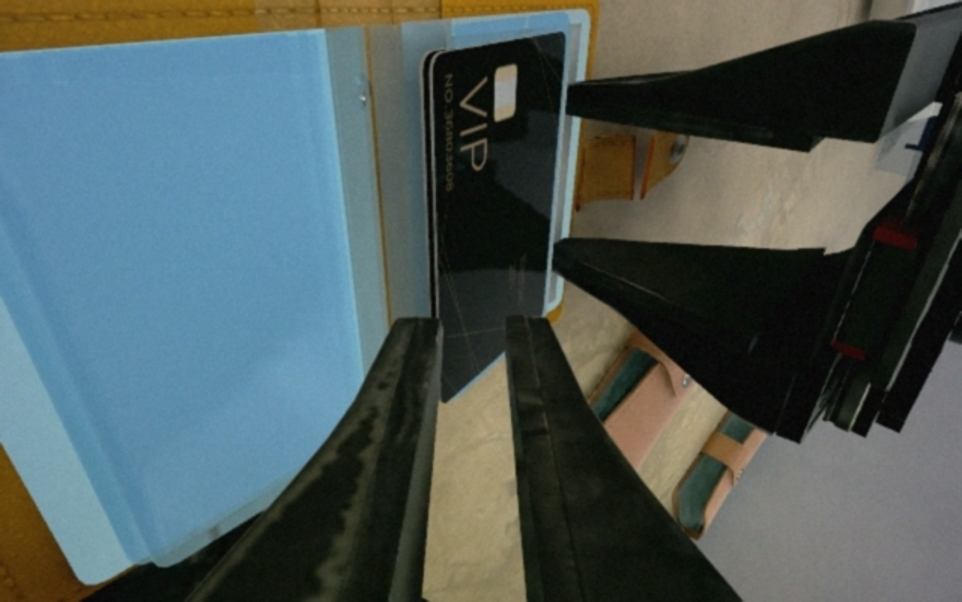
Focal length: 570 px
The horizontal offset in the image from the tool tip to point (465, 548) is 0.5 cm left.
The planar move that aligns the end effector with point (919, 384) is 10.5 cm right and 1.7 cm down.
From the end effector fingertips to the black card @ (474, 164) it is 4.8 cm.
